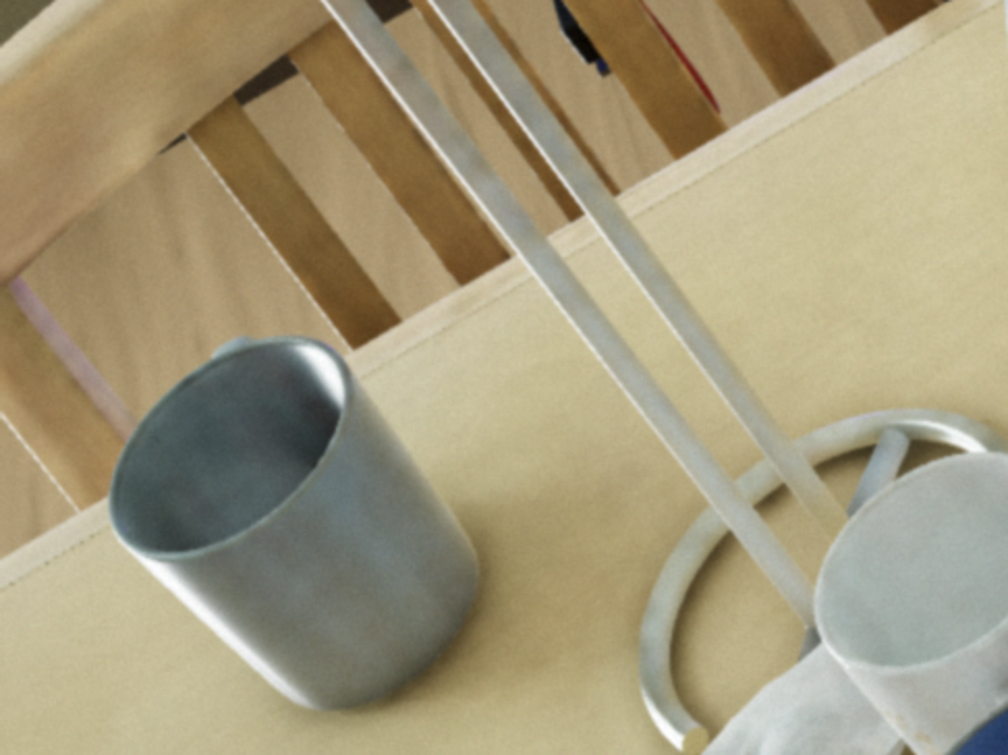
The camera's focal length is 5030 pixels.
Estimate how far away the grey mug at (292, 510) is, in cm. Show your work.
Actual span ≈ 12.1 cm
Edge pixels: (170, 388), (439, 657)
Apparent span = √((439 - 170)² + (657 - 388)²) = 380 px
Distance from the camera = focal length × actual span / apparent span = 5030 × 12.1 / 380 = 160.2 cm
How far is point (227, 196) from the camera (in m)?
3.206
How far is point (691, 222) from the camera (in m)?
1.667
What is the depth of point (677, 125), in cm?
182.5
